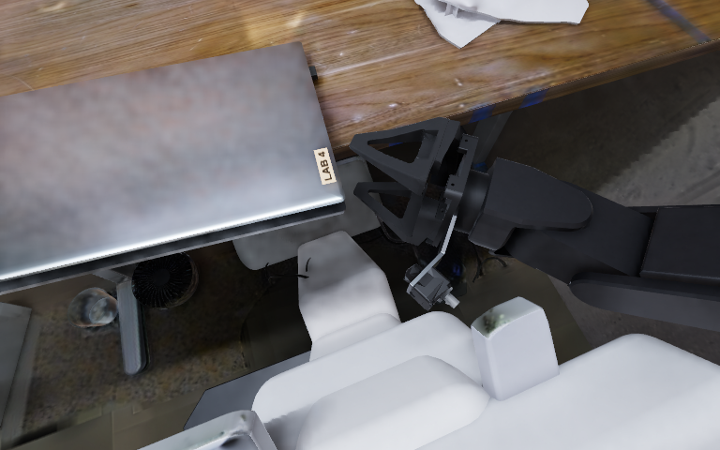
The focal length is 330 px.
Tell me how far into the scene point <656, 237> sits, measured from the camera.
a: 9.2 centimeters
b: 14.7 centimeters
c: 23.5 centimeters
c: 23.5 centimeters
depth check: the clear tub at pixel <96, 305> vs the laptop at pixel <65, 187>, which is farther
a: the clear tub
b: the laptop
a: the clear tub
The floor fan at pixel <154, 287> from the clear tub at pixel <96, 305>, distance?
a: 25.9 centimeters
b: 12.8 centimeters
a: 25.9 centimeters
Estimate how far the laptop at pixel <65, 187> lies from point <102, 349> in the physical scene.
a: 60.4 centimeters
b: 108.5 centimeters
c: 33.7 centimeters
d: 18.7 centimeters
b: 108.5 centimeters
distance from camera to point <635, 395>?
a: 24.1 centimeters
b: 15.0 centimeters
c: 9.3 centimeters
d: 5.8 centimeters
a: 24.1 centimeters
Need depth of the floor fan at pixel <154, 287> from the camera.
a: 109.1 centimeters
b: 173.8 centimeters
a: 109.1 centimeters
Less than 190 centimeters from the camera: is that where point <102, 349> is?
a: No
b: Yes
b: Yes
